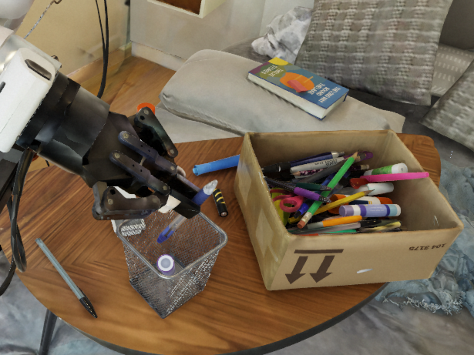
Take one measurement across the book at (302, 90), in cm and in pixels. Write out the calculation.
Actual size ≈ 25.0 cm
Edge pixels: (254, 68), (336, 105)
Apparent size = √((336 - 254)² + (105 - 68)²) = 90 px
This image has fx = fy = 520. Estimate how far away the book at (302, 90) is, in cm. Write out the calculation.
Depth = focal length · actual size / apparent size = 520 · 25.0 / 90 = 144.4 cm
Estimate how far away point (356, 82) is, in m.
1.810
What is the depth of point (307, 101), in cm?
138.3
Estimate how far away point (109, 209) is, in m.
0.450
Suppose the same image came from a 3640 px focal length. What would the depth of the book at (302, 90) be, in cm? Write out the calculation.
Depth = focal length · actual size / apparent size = 3640 · 25.0 / 90 = 1011.1 cm
